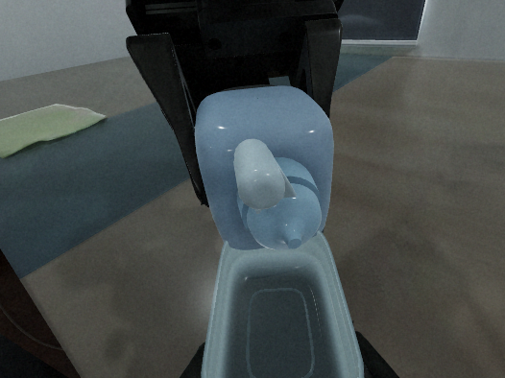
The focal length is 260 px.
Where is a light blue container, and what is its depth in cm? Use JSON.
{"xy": [285, 156], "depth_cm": 9.2}
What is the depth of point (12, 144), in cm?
52.6
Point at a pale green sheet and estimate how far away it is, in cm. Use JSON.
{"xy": [0, 130], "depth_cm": 59.9}
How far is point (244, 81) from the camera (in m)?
0.163
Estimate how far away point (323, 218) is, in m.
0.112
